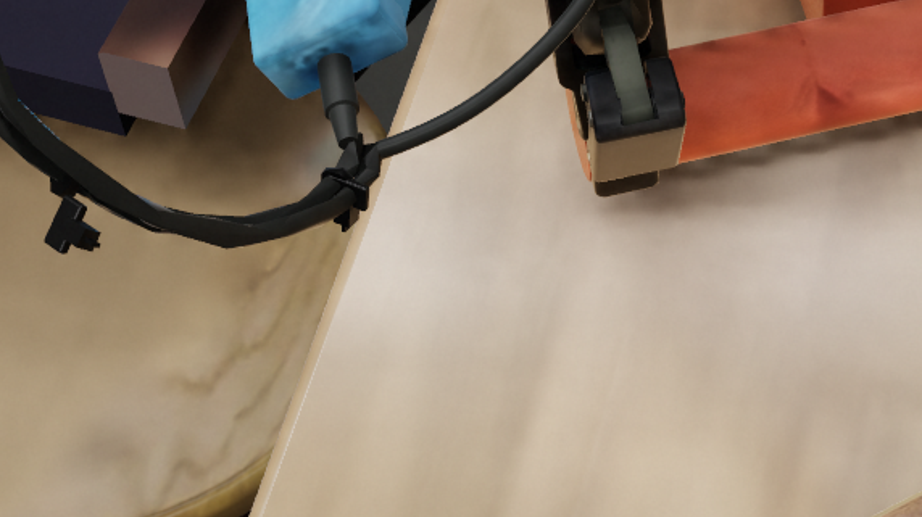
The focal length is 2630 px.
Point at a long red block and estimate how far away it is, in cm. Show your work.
Pixel: (882, 78)
Edge pixels: (836, 14), (860, 123)
Apparent size = sqrt((860 - 836)^2 + (123 - 14)^2) = 112 px
True size: about 3.7 cm
Distance from the camera = focal length * true size / apparent size = 2630 * 3.7 / 112 = 86.9 cm
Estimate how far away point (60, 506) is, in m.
1.187
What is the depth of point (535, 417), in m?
0.842
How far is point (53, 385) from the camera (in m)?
1.227
